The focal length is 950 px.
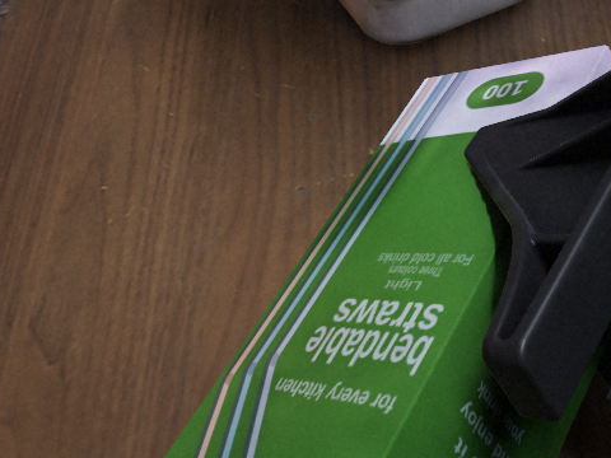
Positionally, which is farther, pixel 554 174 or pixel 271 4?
pixel 271 4

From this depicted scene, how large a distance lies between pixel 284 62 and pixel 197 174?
0.266ft

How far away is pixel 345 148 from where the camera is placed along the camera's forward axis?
0.441 m

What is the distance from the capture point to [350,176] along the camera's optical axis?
429mm

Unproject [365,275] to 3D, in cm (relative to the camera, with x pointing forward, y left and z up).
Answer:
(27.1, -1.7, -1.3)

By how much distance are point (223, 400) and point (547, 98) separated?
5.16 inches

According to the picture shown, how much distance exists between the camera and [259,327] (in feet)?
0.933

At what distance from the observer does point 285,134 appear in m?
0.454

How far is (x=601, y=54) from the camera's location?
0.287 metres

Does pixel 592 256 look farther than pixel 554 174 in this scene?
No

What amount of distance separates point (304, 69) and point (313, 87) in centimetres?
1.5

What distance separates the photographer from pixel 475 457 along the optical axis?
238mm

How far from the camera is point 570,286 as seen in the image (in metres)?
0.188

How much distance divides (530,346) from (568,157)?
0.079 m

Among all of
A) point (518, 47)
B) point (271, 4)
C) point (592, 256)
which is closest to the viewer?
point (592, 256)

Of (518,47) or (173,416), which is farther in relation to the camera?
(518,47)

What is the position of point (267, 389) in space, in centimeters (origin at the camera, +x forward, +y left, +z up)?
(25.8, 1.0, -4.4)

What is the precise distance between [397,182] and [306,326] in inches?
2.32

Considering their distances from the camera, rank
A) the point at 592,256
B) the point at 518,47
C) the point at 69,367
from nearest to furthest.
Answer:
1. the point at 592,256
2. the point at 69,367
3. the point at 518,47

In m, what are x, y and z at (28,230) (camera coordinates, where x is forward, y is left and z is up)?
(0.447, 0.130, -0.001)

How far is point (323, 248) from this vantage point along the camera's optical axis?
0.296 meters

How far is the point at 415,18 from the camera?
1.507 feet

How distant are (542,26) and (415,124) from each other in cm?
17.8
